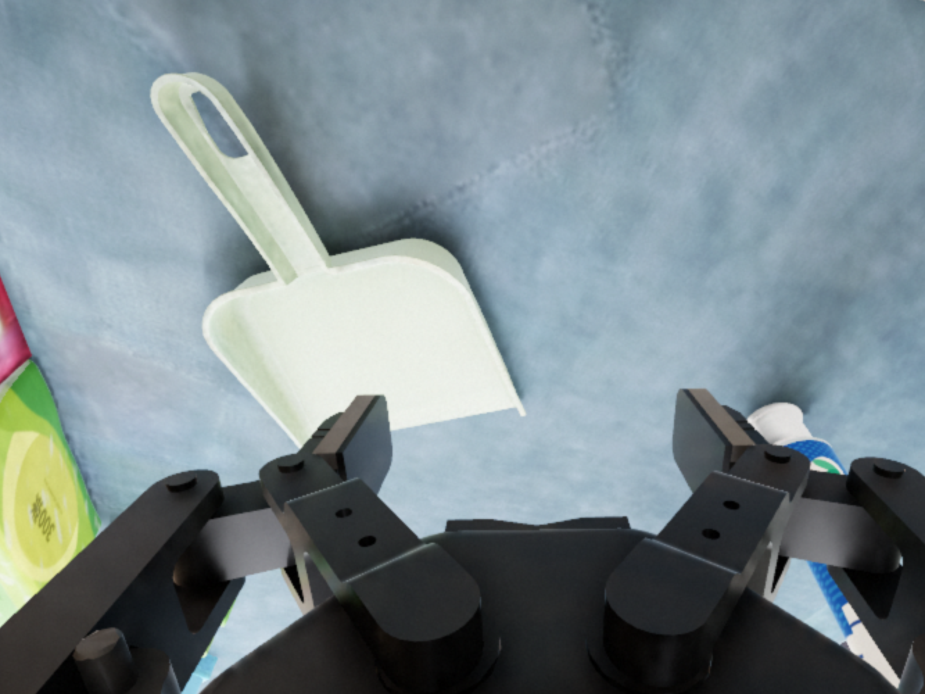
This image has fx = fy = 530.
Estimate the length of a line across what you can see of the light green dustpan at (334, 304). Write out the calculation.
Real size ≈ 17.6 cm
Opposite edges: (151, 98), (438, 421)
Apparent size = √((438 − 151)² + (421 − 98)²) = 432 px
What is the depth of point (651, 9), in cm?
17.4
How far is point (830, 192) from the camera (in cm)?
21.5
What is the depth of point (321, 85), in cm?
18.6
